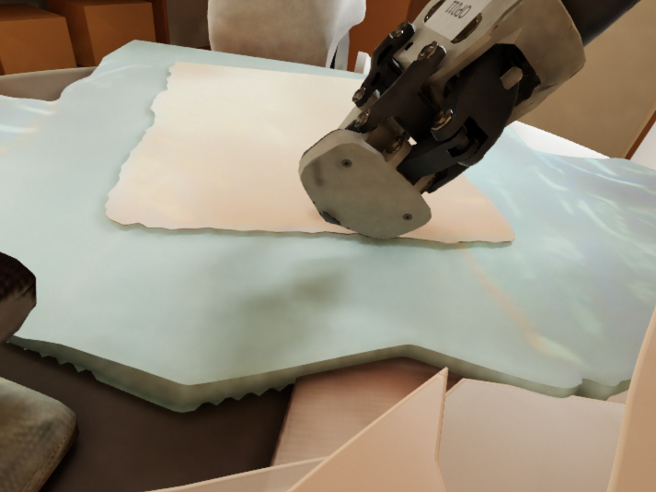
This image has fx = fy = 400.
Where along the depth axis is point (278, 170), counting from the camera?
260 mm

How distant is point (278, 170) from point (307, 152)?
90 mm

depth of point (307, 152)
174 mm

